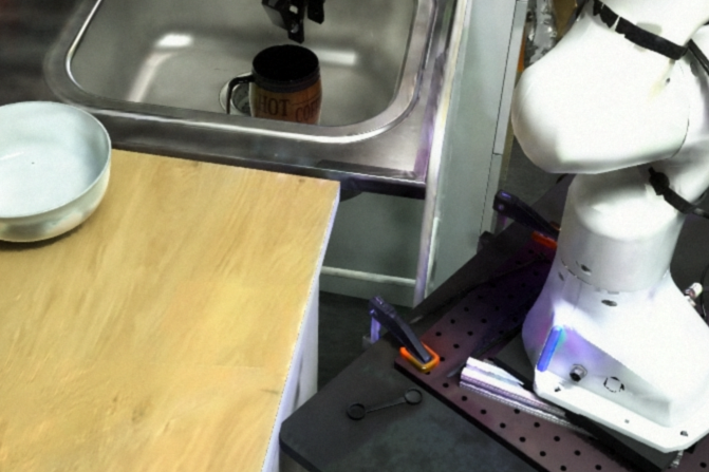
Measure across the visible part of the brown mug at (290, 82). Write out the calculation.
Real size ≈ 10.6 cm
Opposite edges: (241, 76), (322, 87)
Apparent size = sqrt((322 - 241)^2 + (87 - 76)^2) = 82 px
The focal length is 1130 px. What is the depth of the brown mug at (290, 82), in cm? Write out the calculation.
Distance = focal length * real size / apparent size = 1130 * 10.6 / 82 = 146.1 cm
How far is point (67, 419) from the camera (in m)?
1.007
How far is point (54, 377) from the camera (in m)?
1.040
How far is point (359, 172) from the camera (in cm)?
124.8
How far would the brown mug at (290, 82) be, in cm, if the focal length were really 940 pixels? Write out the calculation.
Distance = focal length * real size / apparent size = 940 * 10.6 / 82 = 121.5 cm
